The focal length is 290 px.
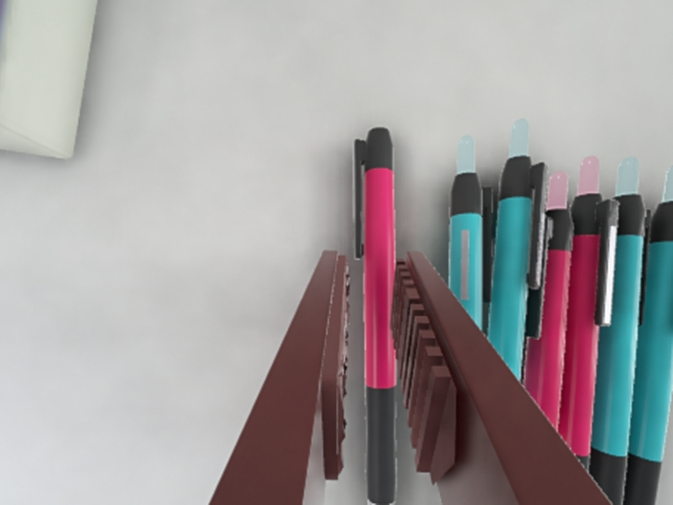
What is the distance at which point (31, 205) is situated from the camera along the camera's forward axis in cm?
10.7

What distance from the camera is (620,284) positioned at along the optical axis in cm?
8.4

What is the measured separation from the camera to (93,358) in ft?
0.320

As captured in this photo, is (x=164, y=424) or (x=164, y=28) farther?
(x=164, y=28)

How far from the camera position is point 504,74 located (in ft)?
0.348

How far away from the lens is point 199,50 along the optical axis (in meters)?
0.112

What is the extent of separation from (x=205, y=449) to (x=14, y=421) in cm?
6.4

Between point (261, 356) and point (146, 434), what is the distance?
46 mm

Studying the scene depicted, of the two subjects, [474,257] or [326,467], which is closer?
[326,467]

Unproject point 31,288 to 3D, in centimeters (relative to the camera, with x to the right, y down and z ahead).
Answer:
(-10.1, 1.4, 10.2)

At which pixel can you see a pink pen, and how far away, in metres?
[594,287], 0.083 metres

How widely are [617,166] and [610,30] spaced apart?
0.046 metres

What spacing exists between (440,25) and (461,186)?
59mm

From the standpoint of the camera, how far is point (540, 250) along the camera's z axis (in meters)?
0.084

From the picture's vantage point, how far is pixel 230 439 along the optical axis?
0.299ft

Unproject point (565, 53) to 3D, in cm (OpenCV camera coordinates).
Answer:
(7.8, -6.5, 10.6)

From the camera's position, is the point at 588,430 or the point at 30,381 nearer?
the point at 588,430

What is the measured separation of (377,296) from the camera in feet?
0.283
